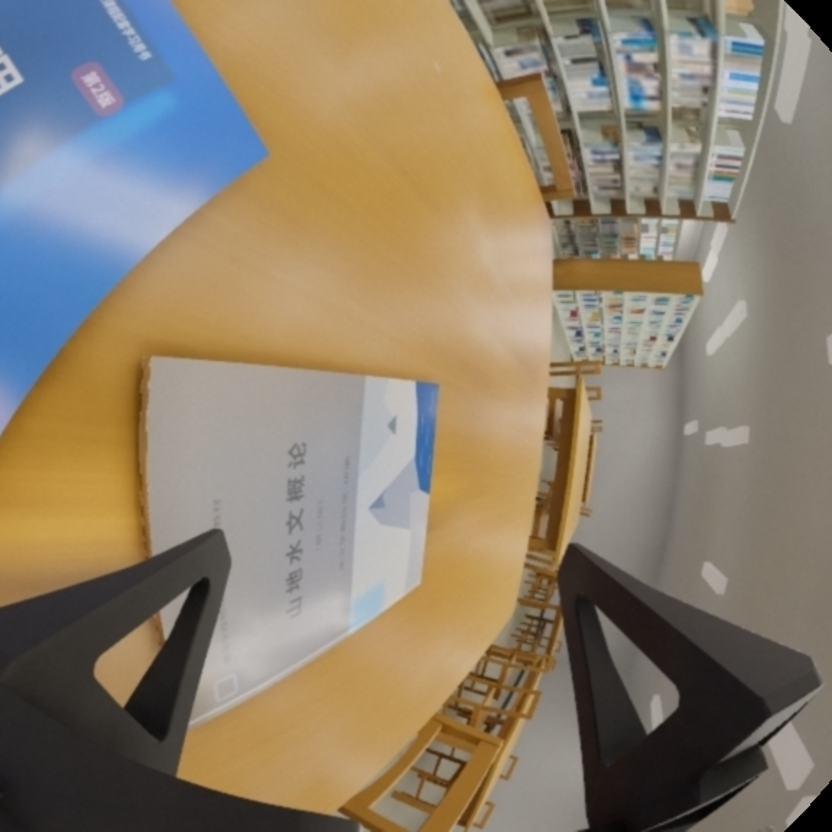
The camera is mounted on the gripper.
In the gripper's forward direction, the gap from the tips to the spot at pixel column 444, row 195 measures 351 mm.
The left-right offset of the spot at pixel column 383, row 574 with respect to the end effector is 11 mm left.
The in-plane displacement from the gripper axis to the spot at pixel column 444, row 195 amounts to 39 mm right and 141 mm up.
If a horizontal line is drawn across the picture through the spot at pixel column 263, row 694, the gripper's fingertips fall above it.
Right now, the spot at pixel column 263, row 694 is 189 mm from the gripper tips.
